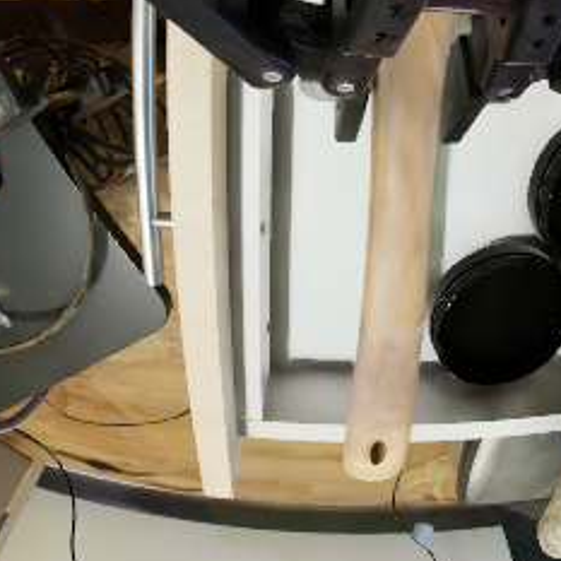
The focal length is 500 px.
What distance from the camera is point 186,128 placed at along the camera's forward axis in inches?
7.40

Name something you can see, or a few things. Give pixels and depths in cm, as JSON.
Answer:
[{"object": "wooden utensil", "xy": [398, 152], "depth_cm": 14.4}]

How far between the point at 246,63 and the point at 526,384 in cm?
31.0

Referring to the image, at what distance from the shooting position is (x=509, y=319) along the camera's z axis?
0.314 m

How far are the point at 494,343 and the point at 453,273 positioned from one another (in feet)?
0.238

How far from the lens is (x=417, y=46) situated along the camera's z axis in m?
0.123

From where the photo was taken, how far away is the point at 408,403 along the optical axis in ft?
0.680

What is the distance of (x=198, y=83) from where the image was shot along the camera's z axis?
7.03 inches

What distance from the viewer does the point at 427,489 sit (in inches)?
59.35

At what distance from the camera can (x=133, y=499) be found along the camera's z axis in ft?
5.086

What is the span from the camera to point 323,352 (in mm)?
341

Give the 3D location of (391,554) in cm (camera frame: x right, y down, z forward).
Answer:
(31.9, 87.6, 139.6)

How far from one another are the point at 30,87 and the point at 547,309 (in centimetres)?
35.1

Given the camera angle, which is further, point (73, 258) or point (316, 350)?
point (316, 350)

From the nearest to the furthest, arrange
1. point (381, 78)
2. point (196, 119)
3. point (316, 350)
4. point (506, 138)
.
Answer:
point (381, 78) < point (196, 119) < point (506, 138) < point (316, 350)

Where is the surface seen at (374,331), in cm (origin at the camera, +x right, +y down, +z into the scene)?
(3.5, 1.9, 18.5)

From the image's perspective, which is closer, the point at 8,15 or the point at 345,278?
the point at 345,278

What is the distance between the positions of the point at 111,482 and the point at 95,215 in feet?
5.186
